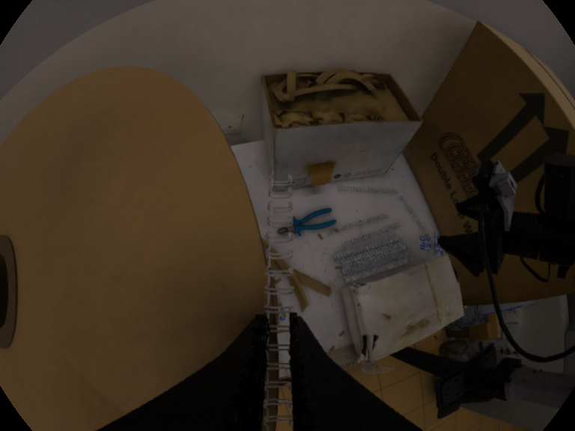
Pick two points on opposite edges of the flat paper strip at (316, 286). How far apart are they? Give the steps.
Physical size: about 9.1 cm
Edge pixels: (295, 275), (330, 293)
Apparent size = sqrt((330 - 295)^2 + (293 - 275)^2) = 39 px
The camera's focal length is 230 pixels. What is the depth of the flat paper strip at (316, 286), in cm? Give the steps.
Distance from the camera = focal length * physical size / apparent size = 230 * 9.1 / 39 = 53.7 cm
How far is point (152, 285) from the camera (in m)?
0.099
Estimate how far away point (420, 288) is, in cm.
40.9
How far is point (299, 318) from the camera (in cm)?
8.1
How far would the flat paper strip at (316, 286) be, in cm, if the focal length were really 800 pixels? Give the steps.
Distance from the camera = focal length * physical size / apparent size = 800 * 9.1 / 39 = 186.7 cm
